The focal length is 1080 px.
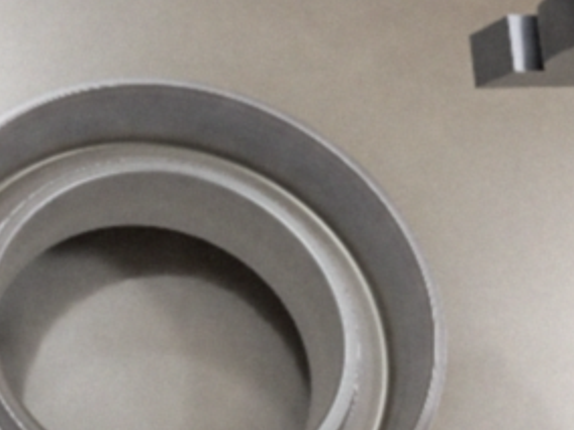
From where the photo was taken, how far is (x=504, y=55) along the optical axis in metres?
0.066

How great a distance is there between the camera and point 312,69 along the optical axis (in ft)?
0.703

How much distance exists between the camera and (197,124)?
162 millimetres

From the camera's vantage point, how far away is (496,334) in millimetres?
189

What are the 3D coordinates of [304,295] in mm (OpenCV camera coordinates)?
(2, 12, 162)

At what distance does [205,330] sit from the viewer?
17.2 cm

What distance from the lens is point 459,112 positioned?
0.719ft

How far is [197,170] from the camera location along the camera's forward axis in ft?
0.524

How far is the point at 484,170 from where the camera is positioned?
211mm

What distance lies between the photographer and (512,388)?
0.183m
